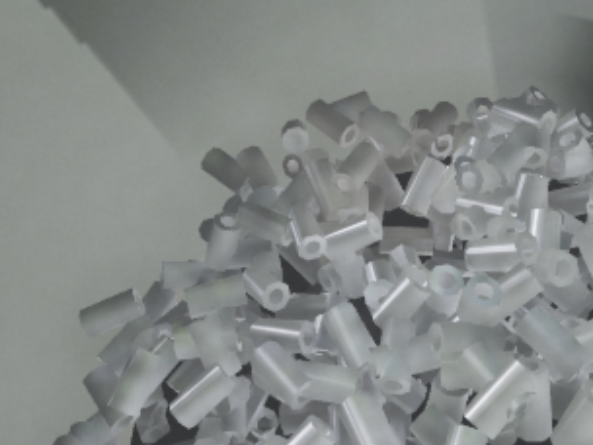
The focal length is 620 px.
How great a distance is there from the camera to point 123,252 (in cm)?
13.9

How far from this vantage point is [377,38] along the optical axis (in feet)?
0.411

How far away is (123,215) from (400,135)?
6.1cm

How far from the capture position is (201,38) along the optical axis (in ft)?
0.398

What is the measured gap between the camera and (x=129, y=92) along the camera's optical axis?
0.401 feet

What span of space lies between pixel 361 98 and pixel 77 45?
0.056m

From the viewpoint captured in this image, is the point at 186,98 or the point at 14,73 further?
the point at 186,98

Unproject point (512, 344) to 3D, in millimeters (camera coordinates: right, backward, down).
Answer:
(38, -108, 22)

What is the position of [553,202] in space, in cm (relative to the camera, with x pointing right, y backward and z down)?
(4.8, -11.2, -0.4)

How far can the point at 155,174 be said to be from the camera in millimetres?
136

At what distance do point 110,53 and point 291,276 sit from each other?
5.6 centimetres

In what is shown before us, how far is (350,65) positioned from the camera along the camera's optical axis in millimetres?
132

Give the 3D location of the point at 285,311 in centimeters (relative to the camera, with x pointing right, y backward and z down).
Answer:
(-0.2, -12.3, 1.7)

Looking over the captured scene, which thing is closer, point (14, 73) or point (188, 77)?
point (14, 73)

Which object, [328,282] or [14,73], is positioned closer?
[14,73]

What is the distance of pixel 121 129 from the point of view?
0.125m

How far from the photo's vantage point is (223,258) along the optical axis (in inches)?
4.98

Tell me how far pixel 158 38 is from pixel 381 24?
0.043 m

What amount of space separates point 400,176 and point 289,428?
59 mm

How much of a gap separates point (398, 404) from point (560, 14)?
0.248 feet

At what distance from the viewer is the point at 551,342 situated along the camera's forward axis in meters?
0.091
